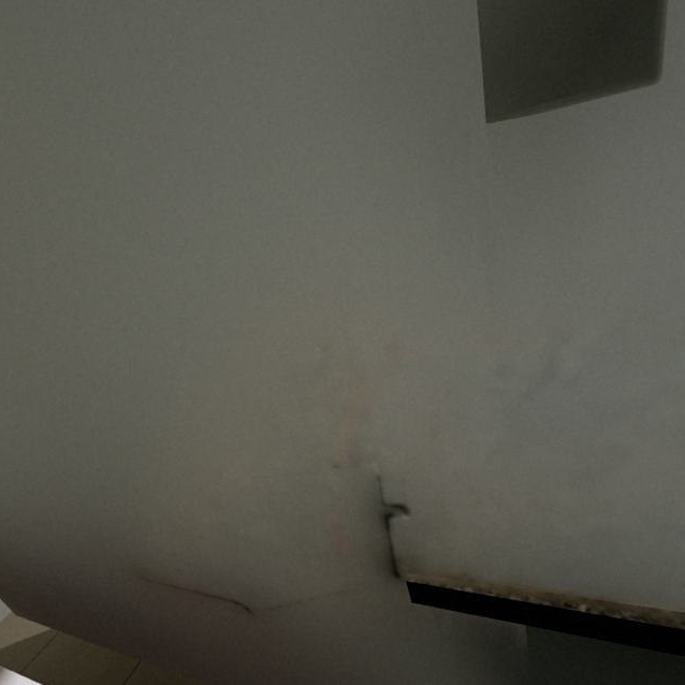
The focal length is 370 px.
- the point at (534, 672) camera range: 12 in
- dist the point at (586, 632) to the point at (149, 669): 53 in
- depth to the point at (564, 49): 6 in
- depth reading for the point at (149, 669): 44 in
